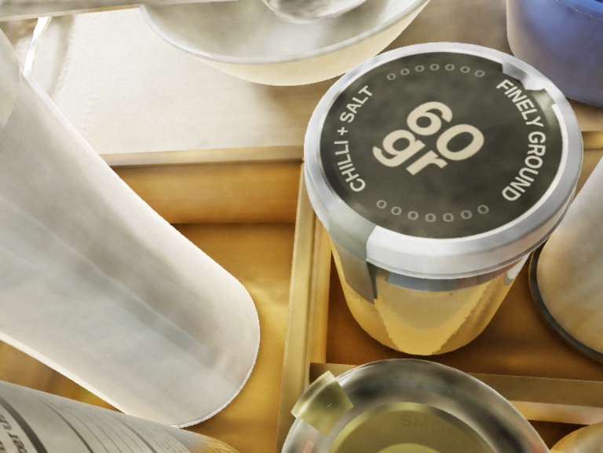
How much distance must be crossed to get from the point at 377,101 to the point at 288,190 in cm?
7.0

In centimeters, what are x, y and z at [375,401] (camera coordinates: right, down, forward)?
(1.3, 3.2, 8.9)

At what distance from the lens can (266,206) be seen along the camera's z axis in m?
0.185

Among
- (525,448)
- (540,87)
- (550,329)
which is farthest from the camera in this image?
(550,329)

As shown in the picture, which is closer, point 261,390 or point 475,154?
point 475,154

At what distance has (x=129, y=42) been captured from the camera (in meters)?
0.280

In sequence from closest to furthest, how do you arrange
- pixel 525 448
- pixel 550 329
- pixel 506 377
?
pixel 525 448, pixel 506 377, pixel 550 329

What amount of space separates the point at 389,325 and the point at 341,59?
0.103 meters

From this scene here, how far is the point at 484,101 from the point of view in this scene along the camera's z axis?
10.4 cm

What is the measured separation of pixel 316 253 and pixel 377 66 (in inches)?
2.30

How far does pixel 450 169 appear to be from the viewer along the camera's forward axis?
0.321ft

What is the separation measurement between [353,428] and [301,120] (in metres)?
0.168

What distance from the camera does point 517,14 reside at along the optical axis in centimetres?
20.3

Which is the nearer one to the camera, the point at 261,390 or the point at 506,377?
the point at 506,377

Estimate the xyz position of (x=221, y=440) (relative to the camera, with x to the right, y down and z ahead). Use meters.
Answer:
(-0.027, 0.071, 0.162)

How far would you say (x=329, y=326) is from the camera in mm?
174

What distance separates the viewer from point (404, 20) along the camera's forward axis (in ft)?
0.595

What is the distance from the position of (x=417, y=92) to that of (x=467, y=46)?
0.016 meters

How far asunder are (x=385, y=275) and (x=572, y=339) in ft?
0.275

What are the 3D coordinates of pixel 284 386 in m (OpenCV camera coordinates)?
(-0.004, 0.041, 0.127)

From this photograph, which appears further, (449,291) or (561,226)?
(561,226)

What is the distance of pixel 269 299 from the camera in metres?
0.182

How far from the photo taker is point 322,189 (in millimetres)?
100
